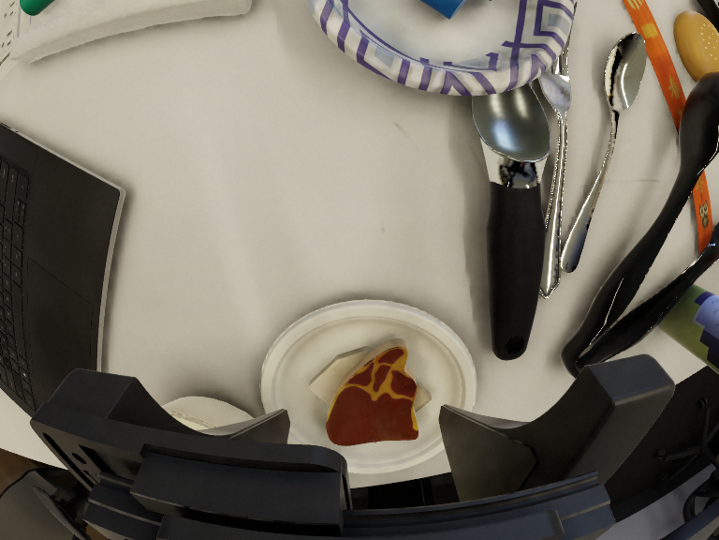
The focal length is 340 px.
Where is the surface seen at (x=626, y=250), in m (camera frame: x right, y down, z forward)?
(0.196, -0.014, 0.197)

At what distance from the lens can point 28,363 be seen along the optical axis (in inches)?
9.17

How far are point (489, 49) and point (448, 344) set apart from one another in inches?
7.03

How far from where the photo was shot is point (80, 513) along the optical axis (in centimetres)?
54.7

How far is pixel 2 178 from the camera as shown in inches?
6.91

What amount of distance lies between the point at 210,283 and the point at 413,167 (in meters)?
0.15

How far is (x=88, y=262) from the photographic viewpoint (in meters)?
0.20

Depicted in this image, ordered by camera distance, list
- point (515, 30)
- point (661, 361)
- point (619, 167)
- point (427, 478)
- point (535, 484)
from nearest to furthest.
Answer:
point (535, 484) → point (515, 30) → point (619, 167) → point (661, 361) → point (427, 478)

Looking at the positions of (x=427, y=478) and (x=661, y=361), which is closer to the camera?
(x=661, y=361)

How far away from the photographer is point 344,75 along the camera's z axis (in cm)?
17.3

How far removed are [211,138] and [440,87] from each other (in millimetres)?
135

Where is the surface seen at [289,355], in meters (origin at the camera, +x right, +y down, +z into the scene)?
(-0.045, 0.055, 0.212)

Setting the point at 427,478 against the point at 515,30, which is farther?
the point at 427,478

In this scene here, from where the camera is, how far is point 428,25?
0.524ft

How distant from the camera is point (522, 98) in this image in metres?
0.17

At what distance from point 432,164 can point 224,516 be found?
189 mm

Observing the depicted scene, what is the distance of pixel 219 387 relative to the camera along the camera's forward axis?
0.24 meters

